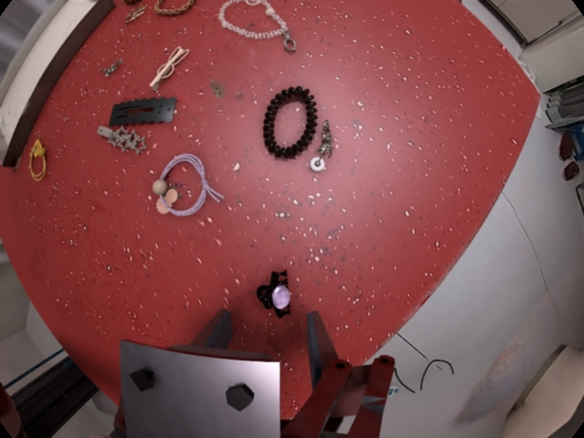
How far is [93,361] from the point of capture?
21.4 centimetres

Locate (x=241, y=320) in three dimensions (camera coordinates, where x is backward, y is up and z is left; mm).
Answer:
(-211, -94, 47)

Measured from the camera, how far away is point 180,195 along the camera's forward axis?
0.671 feet

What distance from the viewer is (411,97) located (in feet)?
0.665

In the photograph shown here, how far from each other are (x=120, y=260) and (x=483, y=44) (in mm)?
519

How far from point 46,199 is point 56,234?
5.2 centimetres

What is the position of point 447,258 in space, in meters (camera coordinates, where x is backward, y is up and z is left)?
(-0.210, -0.040, -0.156)

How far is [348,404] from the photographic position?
0.079 metres

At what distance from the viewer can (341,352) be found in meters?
0.213

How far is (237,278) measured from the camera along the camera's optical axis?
20.9 cm

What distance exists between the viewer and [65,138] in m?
0.201

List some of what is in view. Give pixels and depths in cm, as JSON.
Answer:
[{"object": "white bead strap", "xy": [269, 11], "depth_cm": 19.0}, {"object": "black scalloped snap clip", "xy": [162, 102], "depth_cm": 19.7}, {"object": "silver star hair clip", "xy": [103, 132], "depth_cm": 19.5}, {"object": "black coil hair tie", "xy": [267, 133], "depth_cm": 19.4}, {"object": "purple hair tie", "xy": [158, 185], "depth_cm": 19.1}]

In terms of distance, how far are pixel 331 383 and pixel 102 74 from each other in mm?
363

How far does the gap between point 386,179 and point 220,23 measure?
23.9cm

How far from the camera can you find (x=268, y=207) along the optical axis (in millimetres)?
207
